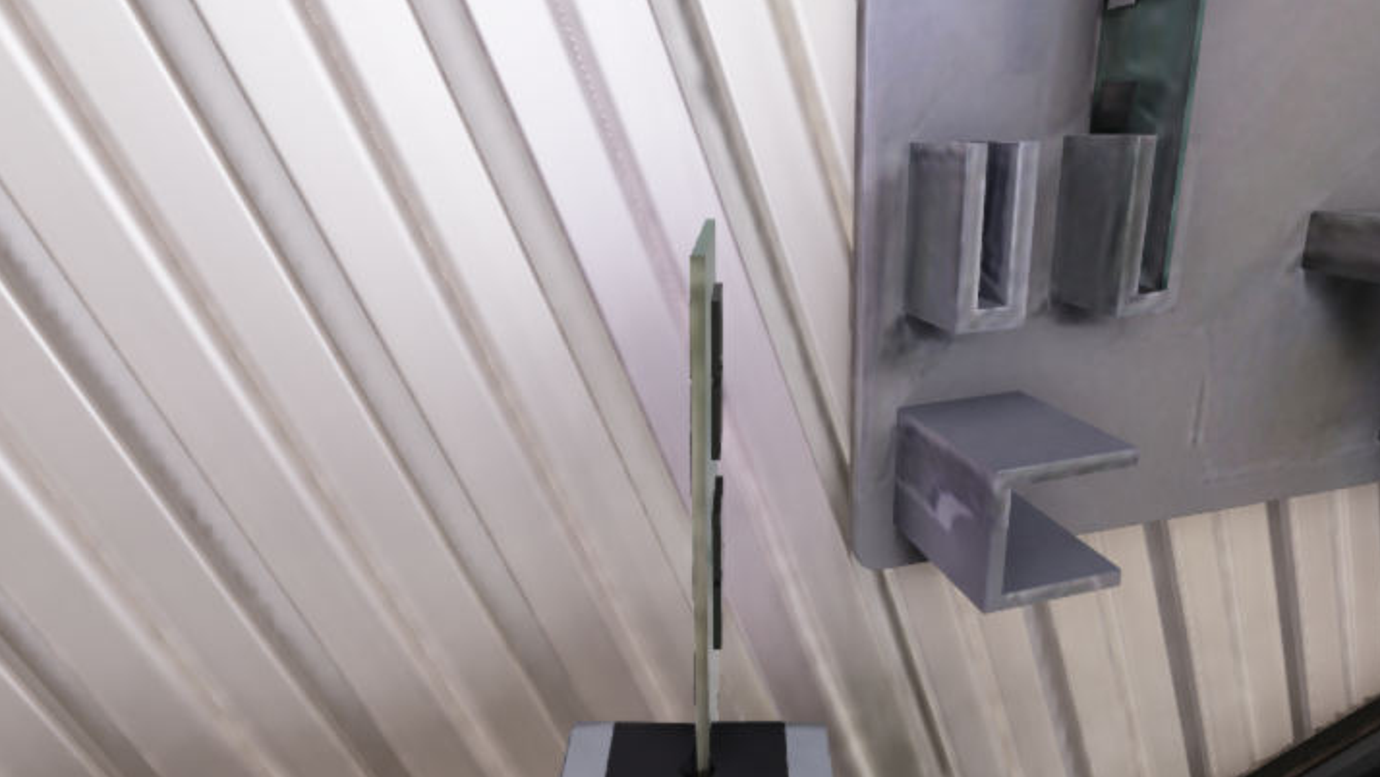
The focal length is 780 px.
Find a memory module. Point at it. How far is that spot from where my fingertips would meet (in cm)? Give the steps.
Where the fingertips would meet: at (702, 745), depth ≈ 10.0 cm
Memory module: at (700, 372), depth ≈ 7.5 cm
Forward = object depth - fingertip depth = 7.5 - 10.0 = -2.5 cm
Right of the fingertips ≈ 0.1 cm
Down from the fingertips ≈ -4.8 cm
Distance = √(forward² + right² + down²) = √((-2.5)² + 0.1² + (-4.8)²) = 5.4 cm
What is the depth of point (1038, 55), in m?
0.162
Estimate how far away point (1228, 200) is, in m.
0.185
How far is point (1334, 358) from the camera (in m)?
0.208
